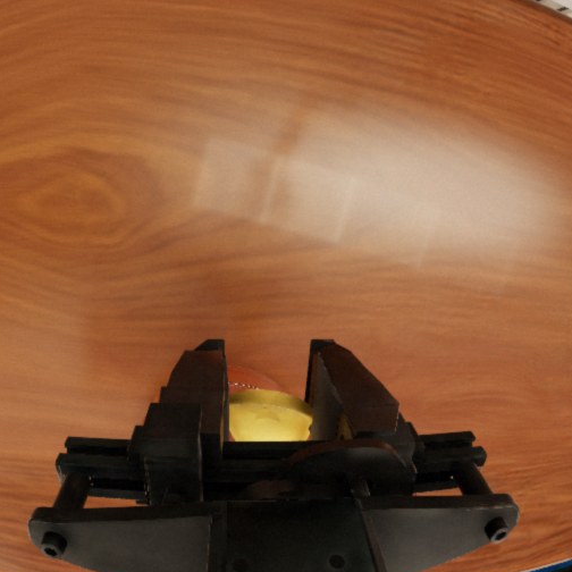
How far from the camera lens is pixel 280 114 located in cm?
17.7

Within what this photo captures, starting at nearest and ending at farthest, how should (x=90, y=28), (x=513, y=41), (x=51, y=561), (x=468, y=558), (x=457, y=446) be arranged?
(x=457, y=446), (x=90, y=28), (x=513, y=41), (x=51, y=561), (x=468, y=558)

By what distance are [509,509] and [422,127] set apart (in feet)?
0.52

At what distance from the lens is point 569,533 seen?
288 millimetres

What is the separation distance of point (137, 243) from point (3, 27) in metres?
0.12

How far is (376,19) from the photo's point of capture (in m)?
0.17

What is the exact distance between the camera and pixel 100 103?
165 mm

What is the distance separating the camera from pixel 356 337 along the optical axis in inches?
8.20

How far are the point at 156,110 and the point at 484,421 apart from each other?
23.5cm

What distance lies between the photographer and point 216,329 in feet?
0.65

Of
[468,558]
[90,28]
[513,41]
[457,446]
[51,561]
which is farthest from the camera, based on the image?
[468,558]

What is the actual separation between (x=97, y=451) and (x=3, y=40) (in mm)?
180

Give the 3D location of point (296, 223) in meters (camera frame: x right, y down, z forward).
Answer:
(0.005, -0.027, 0.190)

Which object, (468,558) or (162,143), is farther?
(468,558)

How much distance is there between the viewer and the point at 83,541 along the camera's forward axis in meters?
0.07

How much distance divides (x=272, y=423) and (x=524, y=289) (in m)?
0.16

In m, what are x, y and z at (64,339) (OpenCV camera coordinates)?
(-0.104, 0.024, 0.190)

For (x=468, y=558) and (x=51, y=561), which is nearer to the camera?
(x=51, y=561)

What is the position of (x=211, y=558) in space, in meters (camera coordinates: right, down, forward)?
(-0.011, 0.042, 0.059)

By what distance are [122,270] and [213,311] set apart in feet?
0.15

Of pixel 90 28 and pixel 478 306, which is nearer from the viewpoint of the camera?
pixel 90 28

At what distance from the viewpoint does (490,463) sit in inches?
9.65

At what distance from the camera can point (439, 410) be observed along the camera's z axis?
0.23 meters
